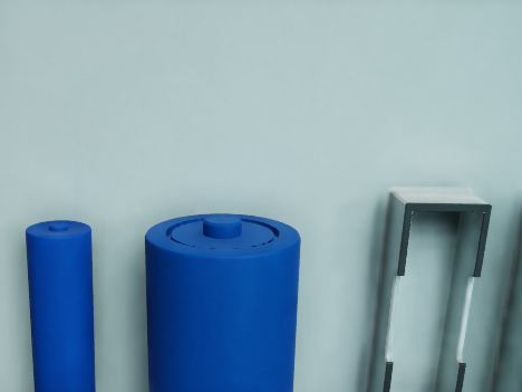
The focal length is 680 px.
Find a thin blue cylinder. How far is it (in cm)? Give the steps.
Position in the image: (60, 290)
Opposite edges: (30, 320), (93, 317)
Apparent size = sqrt((93 - 30)**2 + (320 - 317)**2) = 63 px
True size ~ 1.4 cm
Distance from the camera = focal length * true size / apparent size = 680 * 1.4 / 63 = 15.1 cm
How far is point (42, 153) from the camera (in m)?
0.15
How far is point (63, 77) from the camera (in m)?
0.15
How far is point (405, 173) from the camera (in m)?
0.15
